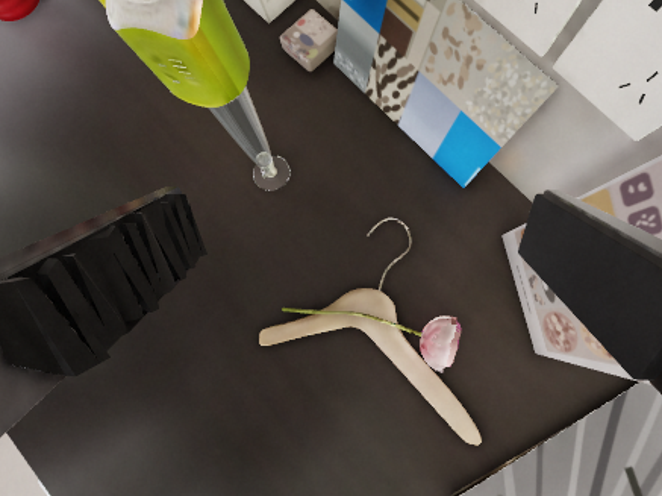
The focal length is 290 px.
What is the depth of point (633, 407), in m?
0.31
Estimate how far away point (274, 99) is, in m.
0.37
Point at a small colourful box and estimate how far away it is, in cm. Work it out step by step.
Location: (315, 44)
Edge pixels: (293, 57), (328, 22)
Apparent size = √((328 − 293)² + (57 − 22)²) = 49 px
Actual size ≈ 6.4 cm
Distance = focal length × actual size ÷ apparent size = 290 × 6.4 ÷ 49 = 37.9 cm
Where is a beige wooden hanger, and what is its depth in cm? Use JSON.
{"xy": [415, 372], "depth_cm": 31.6}
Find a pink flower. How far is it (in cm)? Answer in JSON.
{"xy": [443, 331], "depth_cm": 28.3}
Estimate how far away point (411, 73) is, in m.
0.31
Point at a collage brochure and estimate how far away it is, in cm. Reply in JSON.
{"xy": [424, 25], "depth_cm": 27.4}
